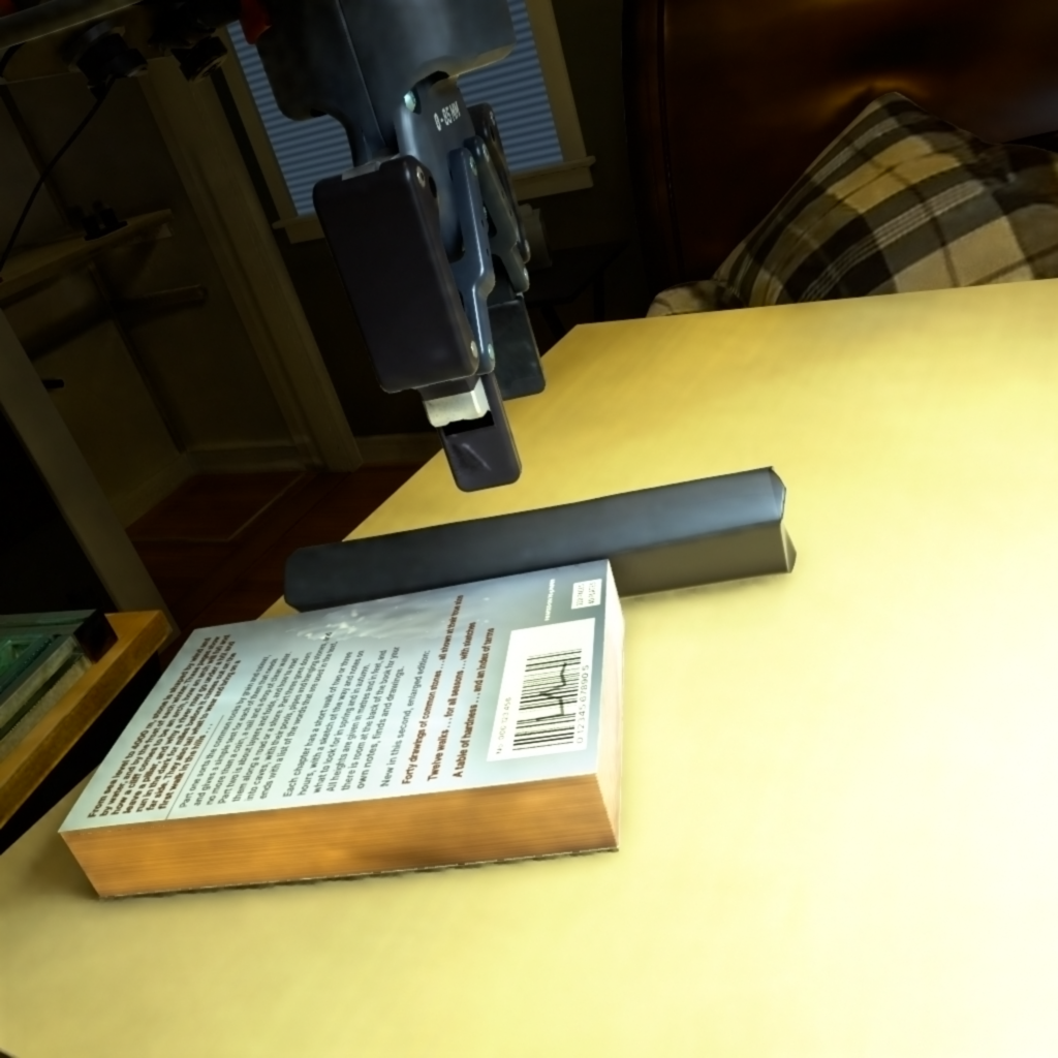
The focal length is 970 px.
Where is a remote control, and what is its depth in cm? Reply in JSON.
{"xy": [645, 534], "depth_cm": 34.3}
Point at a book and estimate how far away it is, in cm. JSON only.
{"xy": [379, 759], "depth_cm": 28.7}
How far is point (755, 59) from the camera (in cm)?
189.0
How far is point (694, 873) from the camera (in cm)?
25.9
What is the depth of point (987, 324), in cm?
51.4
